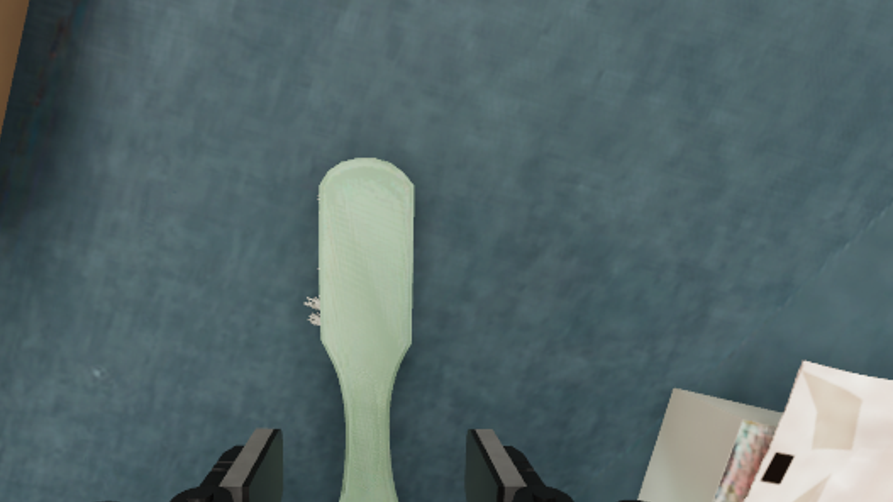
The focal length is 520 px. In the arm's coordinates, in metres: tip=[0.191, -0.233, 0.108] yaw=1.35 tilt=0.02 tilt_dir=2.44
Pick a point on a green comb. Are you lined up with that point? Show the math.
Green comb: at (383, 231)
Where the gripper would land: (374, 407)
Error right in the image ≈ 0.002 m
Error up in the image ≈ 0.067 m
Image right, in the arm's axes = (cos(yaw), sin(yaw)) = (cos(1.35), sin(1.35)) = (0.219, 0.976)
Image up, in the arm's axes = (-sin(yaw), cos(yaw)) = (-0.976, 0.219)
Move = error right * image right + error up * image up = 0.002 * (0.219, 0.976) + 0.067 * (-0.976, 0.219) = (-0.065, 0.017) m
New position = tip + move = (0.191, -0.233) + (-0.065, 0.017) = (0.126, -0.216) m
Length of the move = sqrt((-0.065)^2 + 0.017^2) = 0.067 m
Lined up (within 0.02 m)? 0.067 >= 0.02, so no
